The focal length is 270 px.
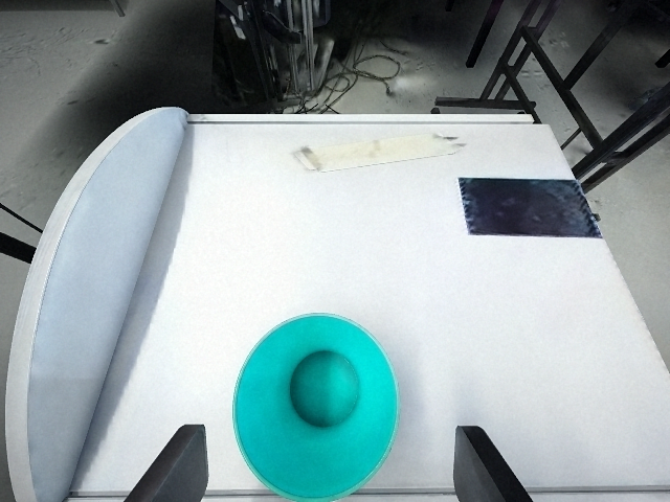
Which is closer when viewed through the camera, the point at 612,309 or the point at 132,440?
the point at 132,440

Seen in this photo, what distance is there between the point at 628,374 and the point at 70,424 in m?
0.279

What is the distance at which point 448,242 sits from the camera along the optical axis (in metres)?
0.176

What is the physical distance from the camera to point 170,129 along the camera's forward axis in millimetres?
197

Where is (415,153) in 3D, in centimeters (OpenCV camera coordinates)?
(6.2, -7.6, 20.8)

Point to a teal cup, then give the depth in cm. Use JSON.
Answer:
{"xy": [324, 386], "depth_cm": 13.7}

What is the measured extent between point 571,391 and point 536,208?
115mm

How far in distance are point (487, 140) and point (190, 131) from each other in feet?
0.790

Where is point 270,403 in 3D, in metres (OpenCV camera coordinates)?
(-0.025, 0.060, 0.104)

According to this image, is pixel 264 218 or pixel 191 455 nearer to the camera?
pixel 191 455

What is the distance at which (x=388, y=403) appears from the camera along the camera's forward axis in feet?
0.276

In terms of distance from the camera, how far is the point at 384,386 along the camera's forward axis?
89 mm

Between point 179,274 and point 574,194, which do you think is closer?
point 179,274

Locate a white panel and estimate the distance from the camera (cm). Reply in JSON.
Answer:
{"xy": [80, 227], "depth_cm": 12.7}

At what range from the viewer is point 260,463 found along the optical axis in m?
0.074

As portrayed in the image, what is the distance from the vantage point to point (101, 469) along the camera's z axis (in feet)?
0.408

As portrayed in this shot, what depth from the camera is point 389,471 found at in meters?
0.125

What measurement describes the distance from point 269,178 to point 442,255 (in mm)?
133

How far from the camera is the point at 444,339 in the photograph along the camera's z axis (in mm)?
150
